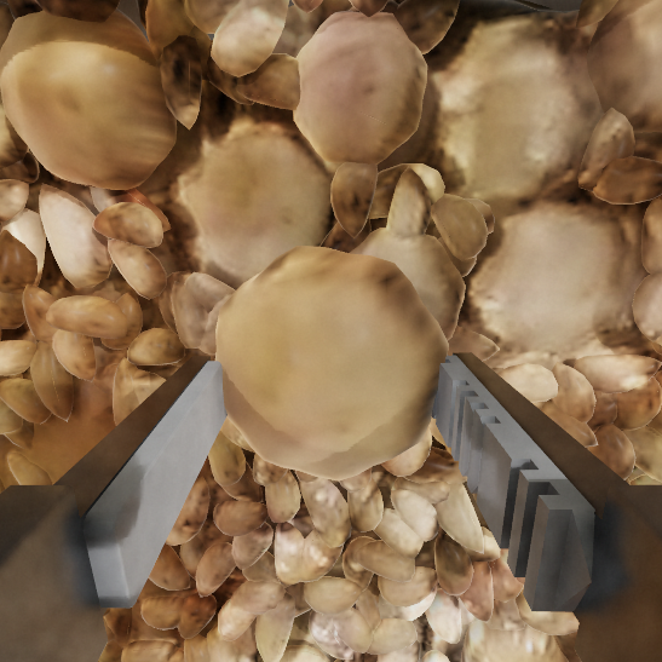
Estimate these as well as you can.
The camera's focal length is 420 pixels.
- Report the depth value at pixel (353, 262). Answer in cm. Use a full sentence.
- The z-distance from the camera to pixel (353, 262) is 7.5 cm.
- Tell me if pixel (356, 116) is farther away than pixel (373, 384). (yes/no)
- Yes
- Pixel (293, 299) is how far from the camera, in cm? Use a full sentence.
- As far as I can tell, pixel (293, 299) is 6.9 cm from the camera.
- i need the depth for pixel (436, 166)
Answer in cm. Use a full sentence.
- The depth at pixel (436, 166) is 13.2 cm.
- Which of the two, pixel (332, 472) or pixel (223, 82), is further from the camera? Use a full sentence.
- Looking at pixel (332, 472) and pixel (223, 82), the one further back is pixel (223, 82).
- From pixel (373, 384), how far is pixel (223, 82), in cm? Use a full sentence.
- Measured in 3D, the distance from pixel (373, 384) to pixel (223, 82) is 9.4 cm.
